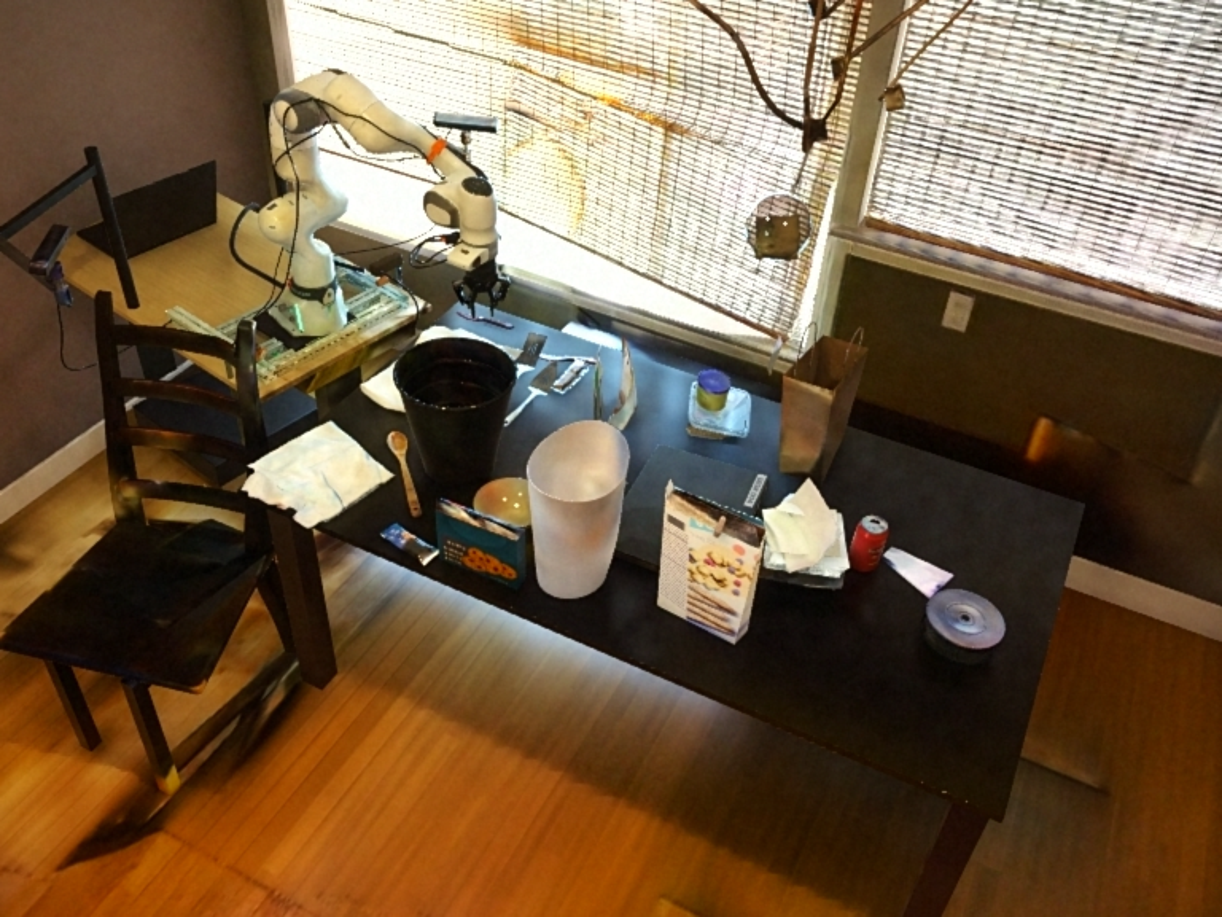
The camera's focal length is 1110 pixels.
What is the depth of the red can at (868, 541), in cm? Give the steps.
Physical size ~ 13.0 cm
Opposite edges: (859, 571), (877, 515)
Size in pixels = sqrt((877 - 859)**2 + (571 - 515)**2) = 59 px
Distance = focal length * physical size / size in pixels = 1110 * 13.0 / 59 = 244.6 cm
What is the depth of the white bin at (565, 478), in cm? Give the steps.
Physical size ~ 36.7 cm
Opposite edges: (578, 422), (578, 597)
Size in pixels = 597 - 422 = 175 px
Distance = focal length * physical size / size in pixels = 1110 * 36.7 / 175 = 232.8 cm
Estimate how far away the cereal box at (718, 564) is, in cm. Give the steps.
Physical size ~ 19.7 cm
Opposite edges: (662, 554), (758, 572)
Size in pixels = sqrt((758 - 662)**2 + (572 - 554)**2) = 98 px
Distance = focal length * physical size / size in pixels = 1110 * 19.7 / 98 = 223.1 cm
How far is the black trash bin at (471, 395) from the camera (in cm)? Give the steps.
Physical size ~ 34.6 cm
Opposite edges: (455, 337), (455, 486)
Size in pixels = 486 - 337 = 149 px
Distance = focal length * physical size / size in pixels = 1110 * 34.6 / 149 = 257.8 cm
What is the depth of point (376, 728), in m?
2.959
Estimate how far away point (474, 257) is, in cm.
251.1
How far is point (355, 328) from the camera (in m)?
3.023
